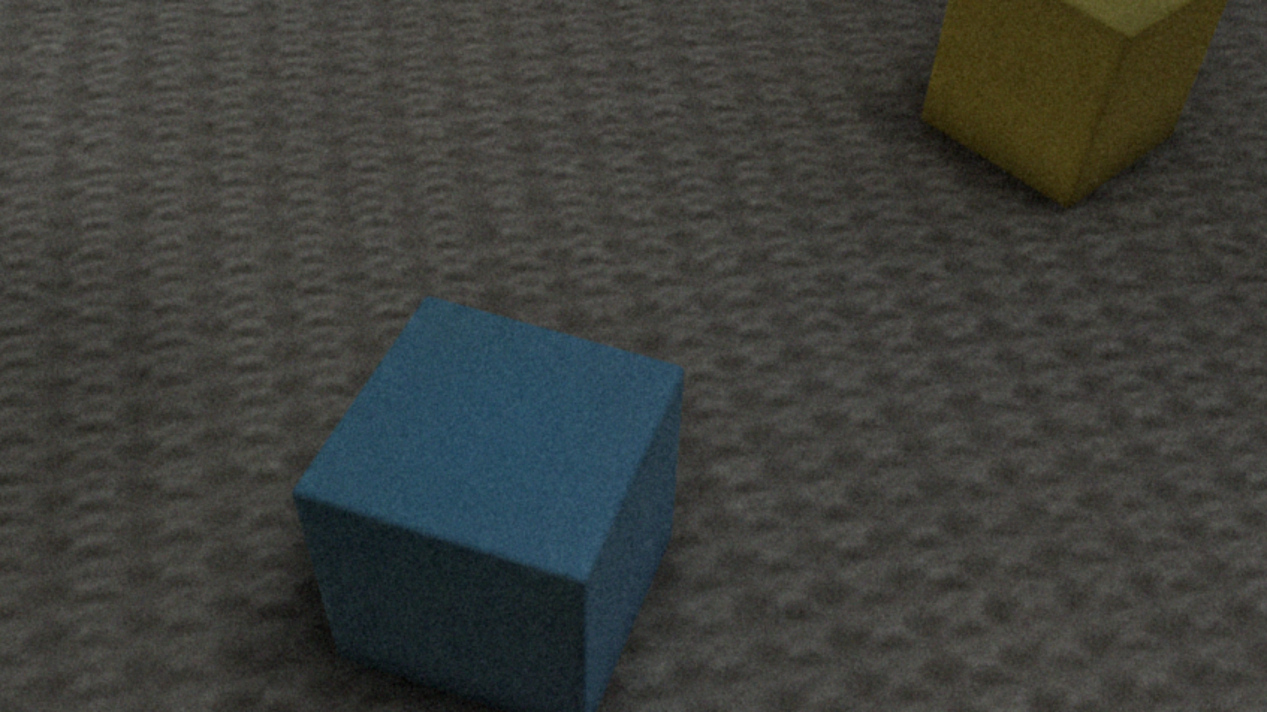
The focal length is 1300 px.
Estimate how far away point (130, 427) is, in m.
0.19
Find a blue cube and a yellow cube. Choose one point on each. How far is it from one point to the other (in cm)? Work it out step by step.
Blue cube: pixel (456, 461), depth: about 14.9 cm
Yellow cube: pixel (1065, 50), depth: about 22.4 cm
Difference across the image: about 11.7 cm
Depth difference = 22.4 - 14.9 = 7.5 cm
Straight-line distance = sqrt(difference across the image^2 + depth difference^2) = sqrt(11.7^2 + 7.5^2) = 13.9 cm
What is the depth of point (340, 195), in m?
0.23
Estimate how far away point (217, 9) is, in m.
0.26
